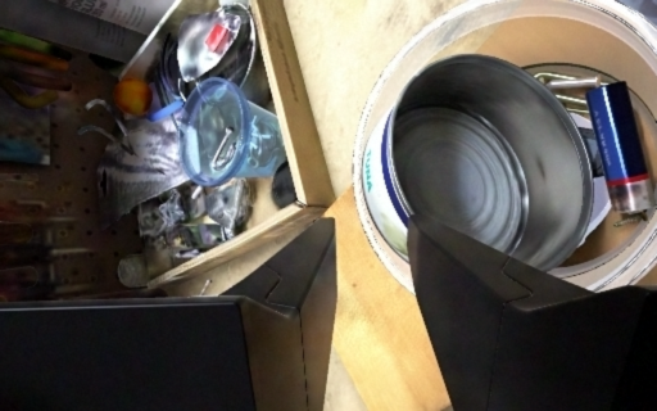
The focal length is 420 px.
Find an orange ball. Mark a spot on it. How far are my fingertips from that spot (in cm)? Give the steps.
Where the fingertips would meet: pixel (371, 235), depth ≈ 11.1 cm
Orange ball: pixel (137, 91), depth ≈ 46.1 cm
Forward = object depth − fingertip depth = 46.1 − 11.1 = 35.0 cm
Right of the fingertips ≈ -22.2 cm
Down from the fingertips ≈ -13.3 cm
Straight-line distance = √(forward² + right² + down²) = √(35.0² + (-22.2)² + (-13.3)²) = 43.5 cm
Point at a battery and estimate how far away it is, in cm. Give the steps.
Position in the image: (621, 185)
Opposite edges: (604, 84), (635, 213)
Size in the image = √((635 − 604)² + (213 − 84)²) = 133 px
Physical size ≈ 5.0 cm
Distance from the camera = focal length × physical size ÷ size in the image = 420 × 5.0 ÷ 133 = 15.8 cm
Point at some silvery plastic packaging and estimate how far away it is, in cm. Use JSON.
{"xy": [155, 159], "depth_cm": 41.7}
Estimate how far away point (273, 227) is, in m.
0.310
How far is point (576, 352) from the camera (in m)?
0.043
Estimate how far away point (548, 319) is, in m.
0.048
